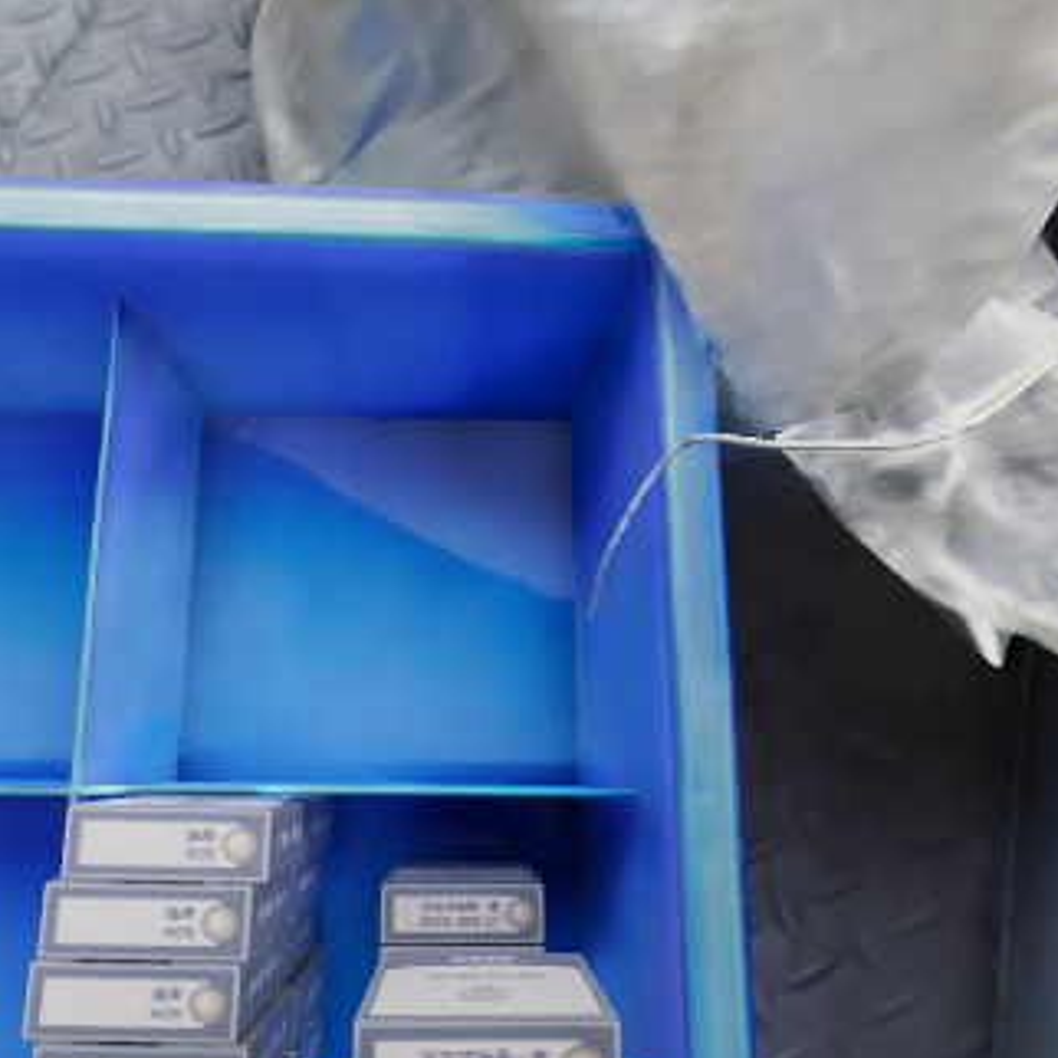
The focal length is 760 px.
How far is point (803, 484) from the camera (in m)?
0.284
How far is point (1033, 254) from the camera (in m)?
0.247
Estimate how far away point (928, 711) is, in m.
0.270
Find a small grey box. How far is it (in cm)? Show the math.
Position in the image: (451, 1046)
Edge pixels: (354, 1038), (621, 1038)
Size in the image = 621 - 354 = 267 px
Real size: about 4.5 cm
Depth = focal length * real size / size in the image = 760 * 4.5 / 267 = 12.8 cm
